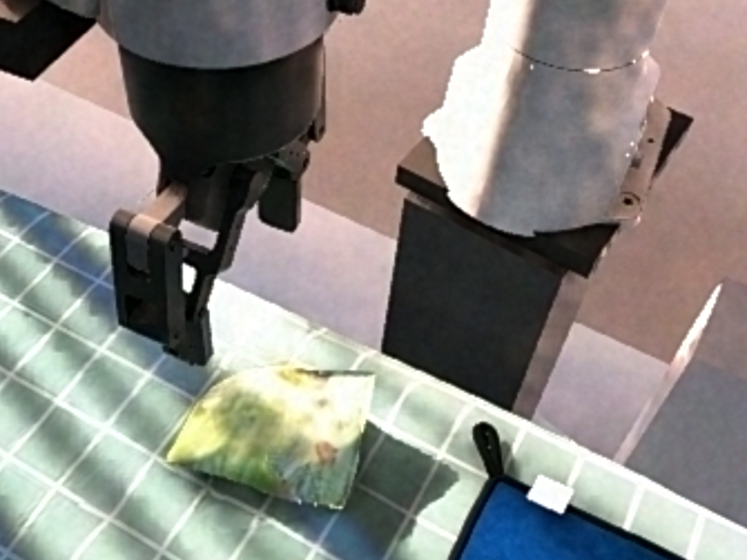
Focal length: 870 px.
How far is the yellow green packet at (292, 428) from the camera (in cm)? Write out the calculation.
Real size: about 10.8 cm
Edge pixels: (194, 409), (360, 442)
Size in the image = sqrt((360 - 194)^2 + (442 - 409)^2) = 169 px
Distance = focal length * real size / size in the image = 870 * 10.8 / 169 = 55.6 cm
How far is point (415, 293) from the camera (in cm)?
77.6
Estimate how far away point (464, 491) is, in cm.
53.8
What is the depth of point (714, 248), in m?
1.579
